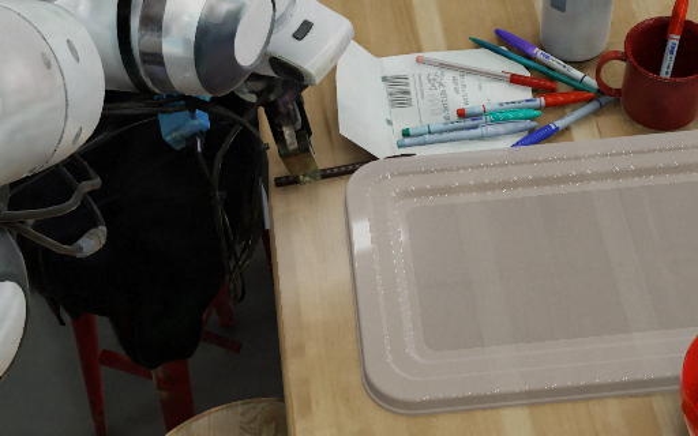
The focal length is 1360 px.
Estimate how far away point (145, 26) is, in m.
1.014
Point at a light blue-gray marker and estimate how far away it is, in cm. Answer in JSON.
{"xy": [450, 138], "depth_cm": 134.9}
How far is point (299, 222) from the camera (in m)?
1.303
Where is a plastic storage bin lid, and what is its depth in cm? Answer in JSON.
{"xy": [494, 315], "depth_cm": 121.4}
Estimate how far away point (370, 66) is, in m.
1.412
